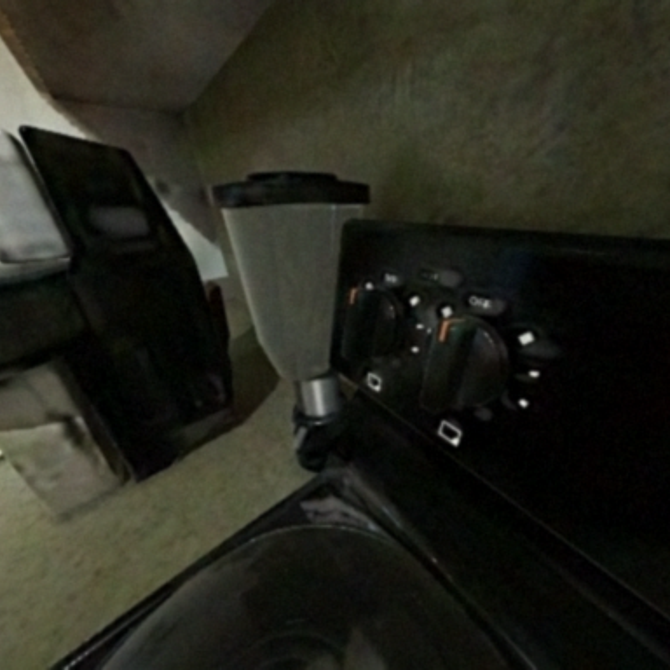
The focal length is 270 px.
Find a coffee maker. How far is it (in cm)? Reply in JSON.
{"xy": [39, 351], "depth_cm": 25.1}
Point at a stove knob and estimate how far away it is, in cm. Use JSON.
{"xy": [477, 367], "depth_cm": 14.1}
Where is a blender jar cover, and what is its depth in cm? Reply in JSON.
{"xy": [260, 196], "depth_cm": 20.0}
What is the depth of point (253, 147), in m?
0.54
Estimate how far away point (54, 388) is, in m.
0.29
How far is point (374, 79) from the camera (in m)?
0.28
